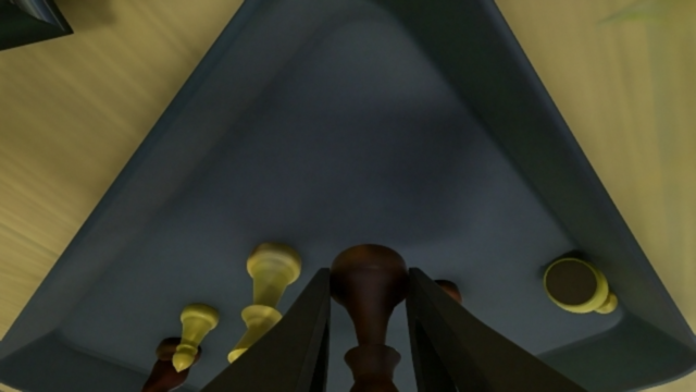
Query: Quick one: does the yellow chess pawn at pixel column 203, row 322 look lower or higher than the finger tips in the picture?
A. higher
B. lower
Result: B
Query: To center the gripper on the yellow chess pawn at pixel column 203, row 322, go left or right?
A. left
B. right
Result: A
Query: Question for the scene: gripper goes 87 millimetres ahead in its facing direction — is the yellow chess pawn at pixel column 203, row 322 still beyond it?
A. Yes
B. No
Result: B
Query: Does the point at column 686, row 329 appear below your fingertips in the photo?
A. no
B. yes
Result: B
